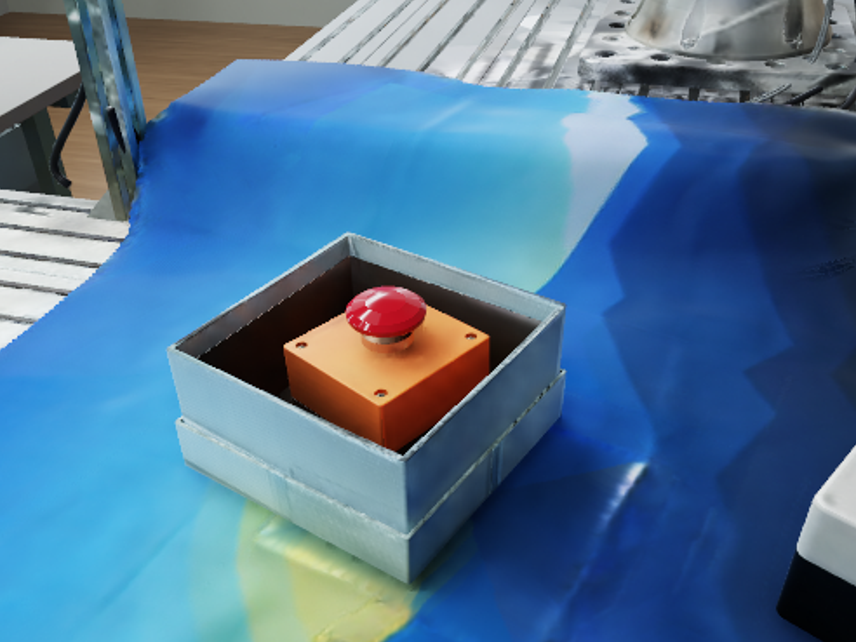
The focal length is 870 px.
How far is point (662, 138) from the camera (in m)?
0.604
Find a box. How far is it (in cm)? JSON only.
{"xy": [272, 488], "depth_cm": 43.0}
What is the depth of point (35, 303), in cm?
62.4
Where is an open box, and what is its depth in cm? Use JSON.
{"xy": [237, 361], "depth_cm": 47.3}
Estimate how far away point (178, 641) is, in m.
0.384
